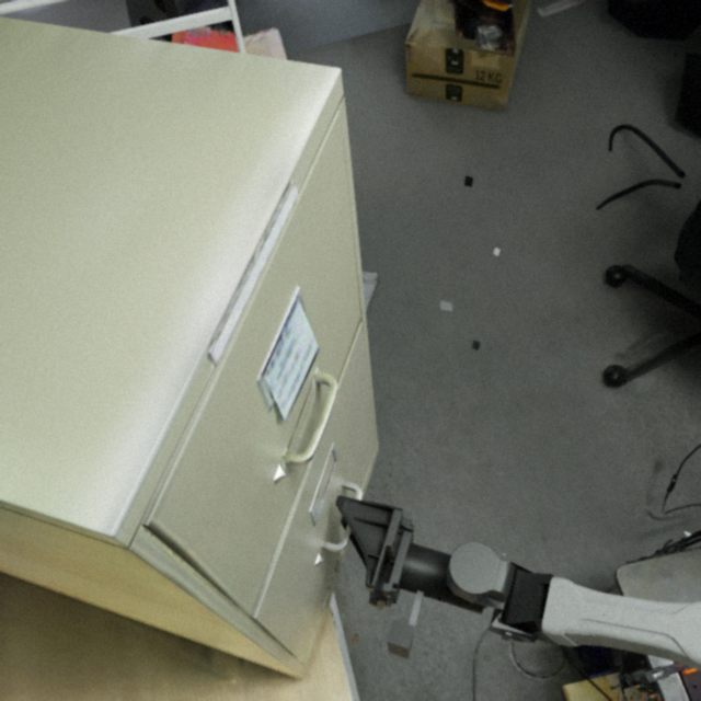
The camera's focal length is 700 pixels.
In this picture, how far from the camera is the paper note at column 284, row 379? approximately 56.3 cm
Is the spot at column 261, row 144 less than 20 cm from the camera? no
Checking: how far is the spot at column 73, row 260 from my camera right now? approximately 46.2 cm
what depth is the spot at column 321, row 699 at approximately 101.7 cm
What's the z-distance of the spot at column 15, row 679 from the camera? approximately 106.0 cm
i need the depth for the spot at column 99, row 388 approximately 41.1 cm
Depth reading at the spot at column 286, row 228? approximately 49.9 cm
